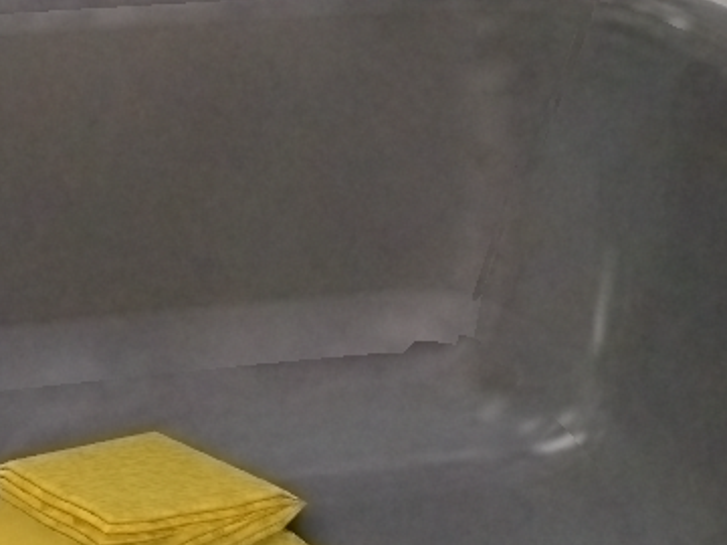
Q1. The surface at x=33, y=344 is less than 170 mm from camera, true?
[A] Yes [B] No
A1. B

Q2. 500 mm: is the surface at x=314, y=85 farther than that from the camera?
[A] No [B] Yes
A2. A

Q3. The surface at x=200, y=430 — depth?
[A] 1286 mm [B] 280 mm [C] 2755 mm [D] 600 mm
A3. B

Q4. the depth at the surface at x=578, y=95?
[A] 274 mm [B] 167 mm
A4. A

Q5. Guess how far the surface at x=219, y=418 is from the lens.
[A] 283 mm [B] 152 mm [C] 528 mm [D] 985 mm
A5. A

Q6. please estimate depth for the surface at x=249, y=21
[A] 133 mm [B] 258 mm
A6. B

